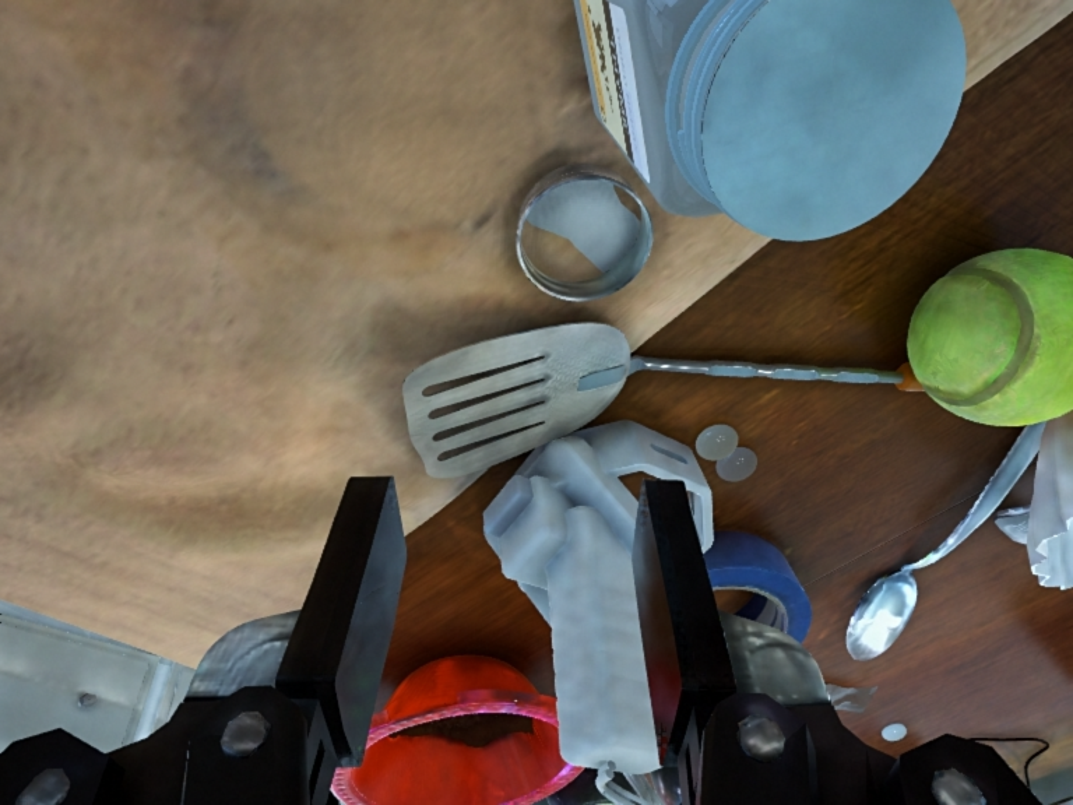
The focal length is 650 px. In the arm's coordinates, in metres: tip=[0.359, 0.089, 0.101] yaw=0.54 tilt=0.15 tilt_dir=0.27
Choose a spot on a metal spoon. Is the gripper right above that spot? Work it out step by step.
Metal spoon: at (878, 601)
Going straight down, the gripper lands at: (471, 226)
Error right in the picture ≈ 0.225 m
Error up in the picture ≈ -0.249 m
Picture right, in the arm's axes = (cos(yaw), sin(yaw)) = (cos(0.54), sin(0.54)) = (0.858, 0.514)
Picture up, in the arm's axes = (-sin(yaw), cos(yaw)) = (-0.514, 0.858)
Move = error right × picture right + error up × picture up = 0.225 × (0.858, 0.514) + (-0.249) × (-0.514, 0.858) = (0.321, -0.098) m
New position = tip + move = (0.359, 0.089) + (0.321, -0.098) = (0.680, -0.009) m
Length of the move = √(0.321² + (-0.098)²) = 0.336 m
Lined up (within 0.02 m)? 0.336 ≥ 0.02, so no
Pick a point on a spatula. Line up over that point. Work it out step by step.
Spatula: at (569, 397)
Going straight down, the gripper lands at: (471, 226)
Error right in the picture ≈ 0.033 m
Error up in the picture ≈ -0.070 m
Picture right, in the arm's axes = (cos(yaw), sin(yaw)) = (cos(0.54), sin(0.54)) = (0.858, 0.514)
Picture up, in the arm's axes = (-sin(yaw), cos(yaw)) = (-0.514, 0.858)
Move = error right × picture right + error up × picture up = 0.033 × (0.858, 0.514) + (-0.070) × (-0.514, 0.858) = (0.064, -0.043) m
New position = tip + move = (0.359, 0.089) + (0.064, -0.043) = (0.423, 0.046) m
Length of the move = √(0.064² + (-0.043)²) = 0.077 m
Lined up to begin with (within 0.02 m)? 0.077 ≥ 0.02, so no
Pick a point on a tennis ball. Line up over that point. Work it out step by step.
Tennis ball: at (1020, 369)
Going straight down, the gripper lands at: (471, 226)
Error right in the picture ≈ 0.174 m
Error up in the picture ≈ -0.039 m
Picture right, in the arm's axes = (cos(yaw), sin(yaw)) = (cos(0.54), sin(0.54)) = (0.858, 0.514)
Picture up, in the arm's axes = (-sin(yaw), cos(yaw)) = (-0.514, 0.858)
Move = error right × picture right + error up × picture up = 0.174 × (0.858, 0.514) + (-0.039) × (-0.514, 0.858) = (0.169, 0.056) m
New position = tip + move = (0.359, 0.089) + (0.169, 0.056) = (0.528, 0.145) m
Length of the move = √(0.169² + 0.056²) = 0.178 m
Lined up to begin with (within 0.02 m)? 0.178 ≥ 0.02, so no
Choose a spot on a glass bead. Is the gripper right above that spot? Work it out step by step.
Glass bead: at (718, 445)
Going straight down, the gripper lands at: (471, 226)
Error right in the picture ≈ 0.101 m
Error up in the picture ≈ -0.107 m
Picture right, in the arm's axes = (cos(yaw), sin(yaw)) = (cos(0.54), sin(0.54)) = (0.858, 0.514)
Picture up, in the arm's axes = (-sin(yaw), cos(yaw)) = (-0.514, 0.858)
Move = error right × picture right + error up × picture up = 0.101 × (0.858, 0.514) + (-0.107) × (-0.514, 0.858) = (0.142, -0.040) m
New position = tip + move = (0.359, 0.089) + (0.142, -0.040) = (0.501, 0.049) m
Length of the move = √(0.142² + (-0.040)²) = 0.148 m
Lined up (within 0.02 m)? 0.148 ≥ 0.02, so no
